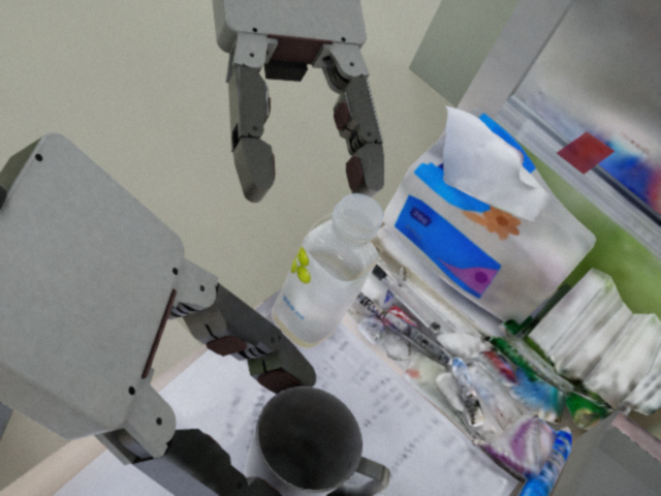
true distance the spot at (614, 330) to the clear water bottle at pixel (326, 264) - 33.7 centimeters
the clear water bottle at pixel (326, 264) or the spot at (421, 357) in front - the clear water bottle at pixel (326, 264)
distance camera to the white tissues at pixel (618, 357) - 74.2 centimeters
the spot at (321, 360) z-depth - 72.1 centimeters
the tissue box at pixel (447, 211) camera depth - 77.1 centimeters
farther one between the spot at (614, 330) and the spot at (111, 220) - the spot at (614, 330)
